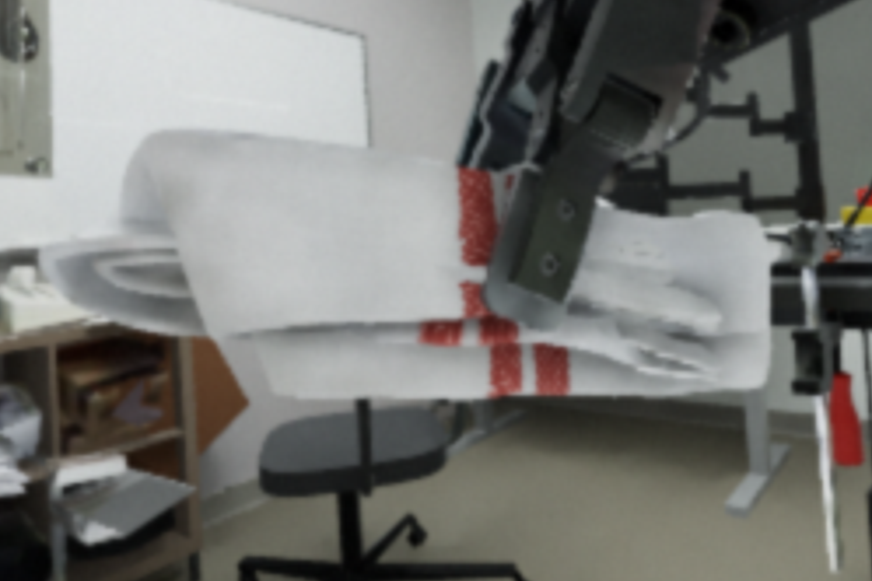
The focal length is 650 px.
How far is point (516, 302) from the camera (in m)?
0.156
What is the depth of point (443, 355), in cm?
16.1
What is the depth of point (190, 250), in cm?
14.0
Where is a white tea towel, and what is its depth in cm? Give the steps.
Position in the image: (344, 225)
Endpoints: (54, 241), (769, 318)
Span in the image = sqrt((769 - 54)**2 + (318 - 241)**2) = 719 px
True span ~ 17.8 cm
Depth = focal length * true span / span in the image = 650 * 17.8 / 719 = 16.1 cm
